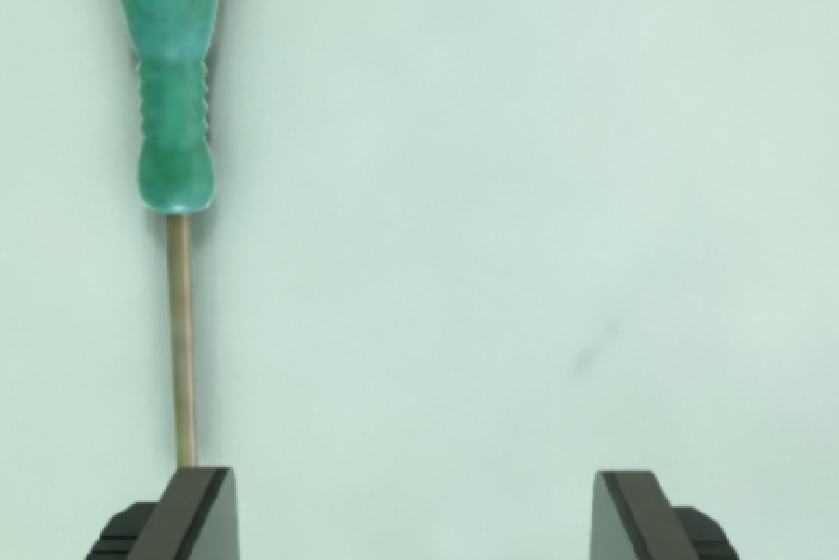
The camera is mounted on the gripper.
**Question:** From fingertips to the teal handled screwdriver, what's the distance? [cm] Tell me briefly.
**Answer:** It measures 16 cm.

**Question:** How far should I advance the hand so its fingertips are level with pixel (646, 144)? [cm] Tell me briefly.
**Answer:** 16 cm along the approach axis.

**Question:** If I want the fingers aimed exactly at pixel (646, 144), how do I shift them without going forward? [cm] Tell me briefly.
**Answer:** Move 6 cm right and 3 cm up.

